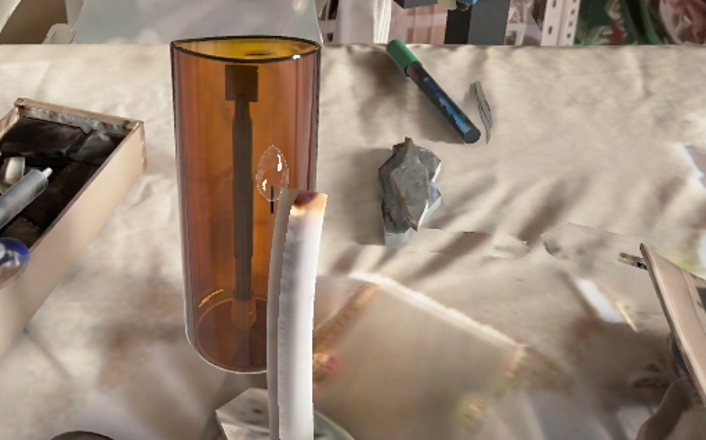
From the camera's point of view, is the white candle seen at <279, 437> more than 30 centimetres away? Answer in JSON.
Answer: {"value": true}
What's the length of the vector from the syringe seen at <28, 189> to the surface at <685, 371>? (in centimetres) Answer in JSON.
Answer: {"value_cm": 37}
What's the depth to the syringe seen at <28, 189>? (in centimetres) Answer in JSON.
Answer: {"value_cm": 57}
